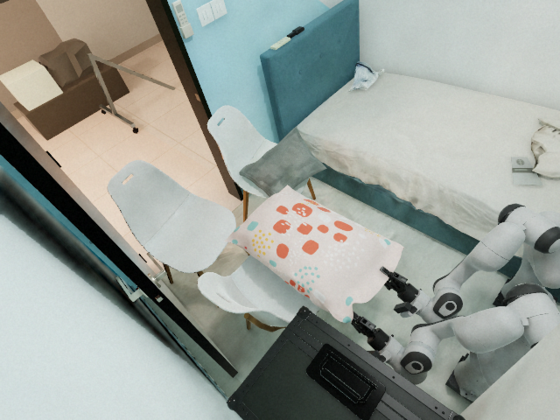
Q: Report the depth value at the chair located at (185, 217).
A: 1.98 meters
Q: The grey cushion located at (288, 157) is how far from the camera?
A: 1.94 meters
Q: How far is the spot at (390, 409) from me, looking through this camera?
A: 0.82 meters
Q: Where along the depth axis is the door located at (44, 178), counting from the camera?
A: 0.70 meters
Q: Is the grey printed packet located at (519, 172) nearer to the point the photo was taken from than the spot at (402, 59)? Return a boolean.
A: true
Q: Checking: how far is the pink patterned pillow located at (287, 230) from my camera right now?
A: 1.45 meters
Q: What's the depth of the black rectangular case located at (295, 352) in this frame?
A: 0.95 meters
